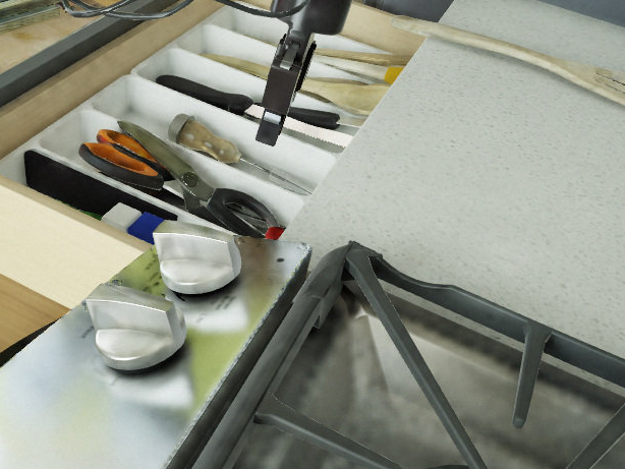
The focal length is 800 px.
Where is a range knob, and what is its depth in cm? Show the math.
Location: (148, 328)
Opposite edges: (95, 333), (183, 314)
Span in pixels = sqrt((183 - 95)^2 + (333 - 314)^2) = 90 px
Actual span: about 5.0 cm
Depth = focal length * actual span / span in pixels = 800 * 5.0 / 90 = 44.4 cm
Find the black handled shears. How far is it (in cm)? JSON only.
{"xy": [217, 216], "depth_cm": 78.3}
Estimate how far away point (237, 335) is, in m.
0.446
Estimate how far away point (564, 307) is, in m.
0.558
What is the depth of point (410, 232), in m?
0.602
